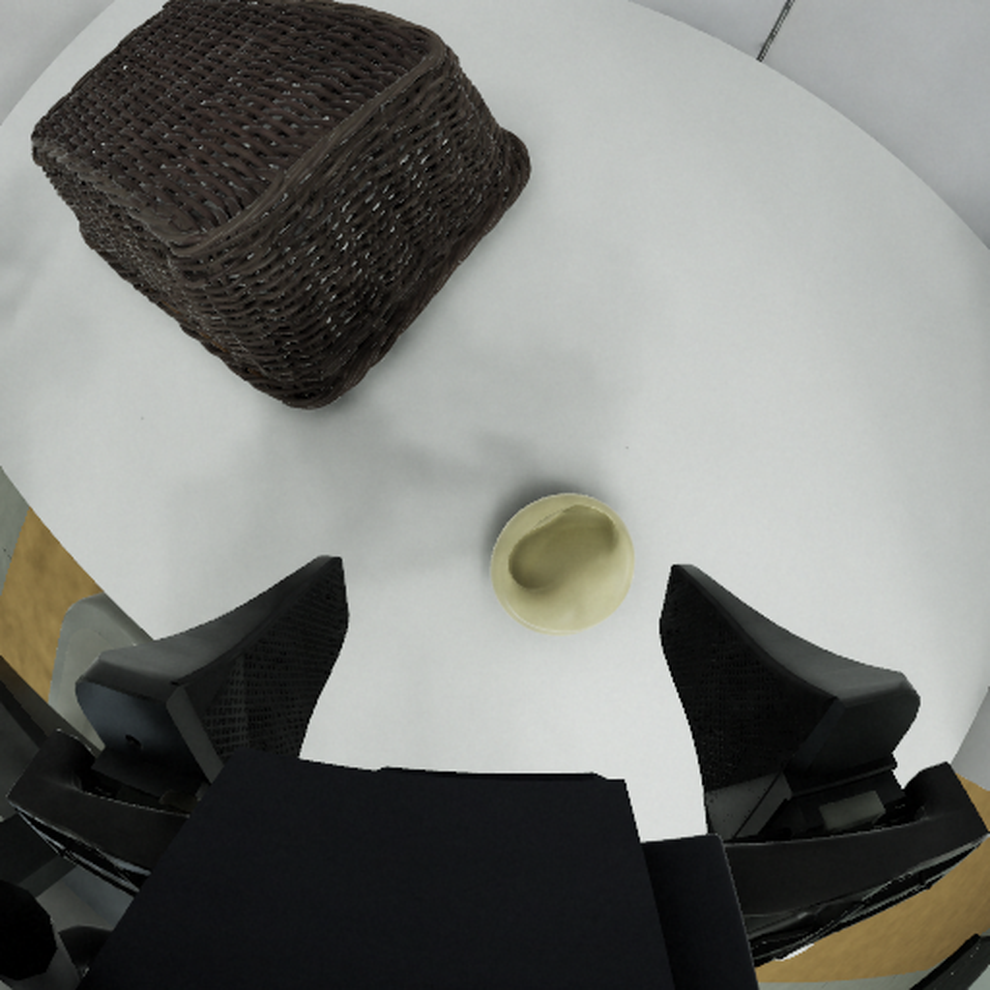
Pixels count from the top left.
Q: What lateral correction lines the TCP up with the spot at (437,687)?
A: Left: 3.2 centimetres
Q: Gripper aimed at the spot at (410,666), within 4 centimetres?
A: No
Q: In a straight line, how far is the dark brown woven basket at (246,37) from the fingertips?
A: Approx. 27.7 centimetres
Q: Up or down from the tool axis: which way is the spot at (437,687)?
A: Down
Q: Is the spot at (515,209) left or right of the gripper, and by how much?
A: Right: 0.2 centimetres
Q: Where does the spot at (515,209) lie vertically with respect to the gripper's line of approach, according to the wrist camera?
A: Up: 12.1 centimetres
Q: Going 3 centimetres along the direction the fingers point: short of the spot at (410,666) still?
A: Yes
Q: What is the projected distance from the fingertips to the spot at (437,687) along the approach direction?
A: Approx. 6.0 centimetres
